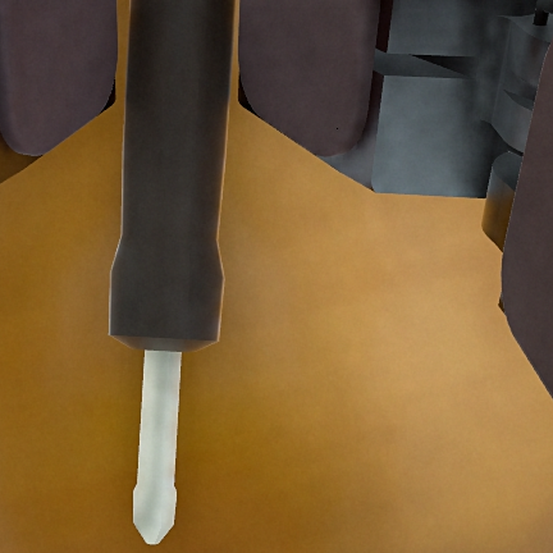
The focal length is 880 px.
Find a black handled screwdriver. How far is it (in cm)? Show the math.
Pixel: (167, 119)
Edge pixels: (111, 267), (224, 273)
Size in the image = √((224 − 111)² + (273 − 267)²) = 113 px
Actual size ≈ 1.8 cm
Distance = focal length × actual size ÷ size in the image = 880 × 1.8 ÷ 113 = 14.0 cm
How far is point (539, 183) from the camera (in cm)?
7.4
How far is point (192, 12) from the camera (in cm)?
13.6
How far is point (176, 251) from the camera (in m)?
0.133
